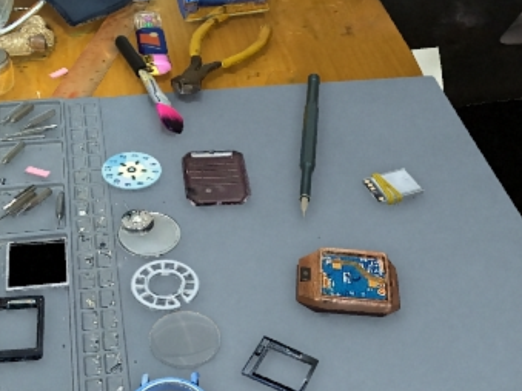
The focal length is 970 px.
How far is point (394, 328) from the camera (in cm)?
51.1
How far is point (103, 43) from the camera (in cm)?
73.0
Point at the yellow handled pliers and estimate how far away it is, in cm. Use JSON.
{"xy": [179, 83], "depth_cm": 67.4}
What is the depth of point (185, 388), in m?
0.467
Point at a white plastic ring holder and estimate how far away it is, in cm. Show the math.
Position in the image: (133, 291)
Edges: (131, 285), (198, 285)
Apparent size = 198 - 131 = 67 px
Physical size ~ 3.6 cm
Distance from the camera = focal length * physical size / apparent size = 970 * 3.6 / 67 = 52.1 cm
